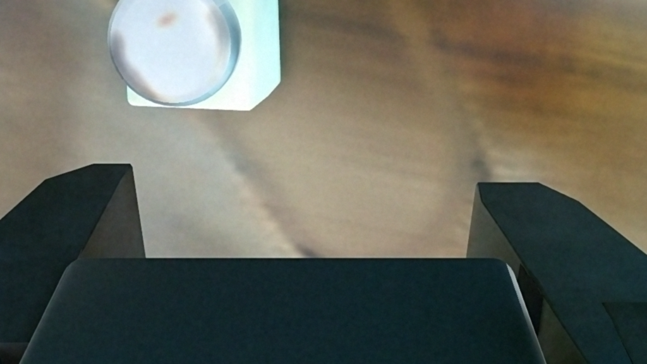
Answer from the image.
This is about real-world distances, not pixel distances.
The vector from point (289, 26) to point (579, 35) has a length of 86 millimeters.
Between point (175, 171) and point (12, 334), the one more in the foreground is point (12, 334).
The distance from the camera to point (599, 122) minus the distance to point (508, 241) comes out to 138 millimeters.
In this image, the depth of point (594, 39) is roughly 227 millimeters.
Looking through the camera, point (579, 35) is about 227 millimeters away.
